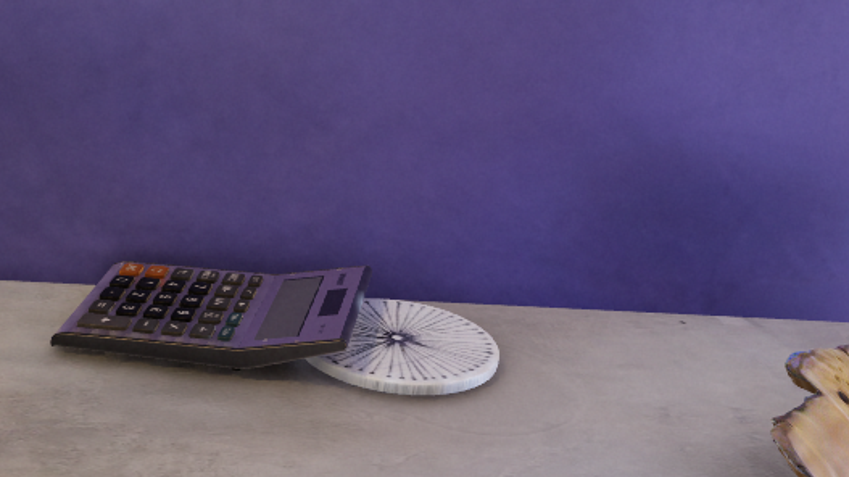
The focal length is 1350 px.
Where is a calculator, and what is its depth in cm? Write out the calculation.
Position in the image: (118, 303)
Opposite edges: (72, 313), (355, 319)
Size in the image = sqrt((355 - 72)**2 + (319 - 313)**2) = 283 px
Actual size ~ 14.1 cm
Depth = focal length * actual size / size in the image = 1350 * 14.1 / 283 = 67.3 cm
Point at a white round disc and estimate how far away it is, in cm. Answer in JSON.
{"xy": [384, 345], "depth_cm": 68.0}
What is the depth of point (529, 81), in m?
0.743
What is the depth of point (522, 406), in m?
0.652
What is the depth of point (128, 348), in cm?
64.6
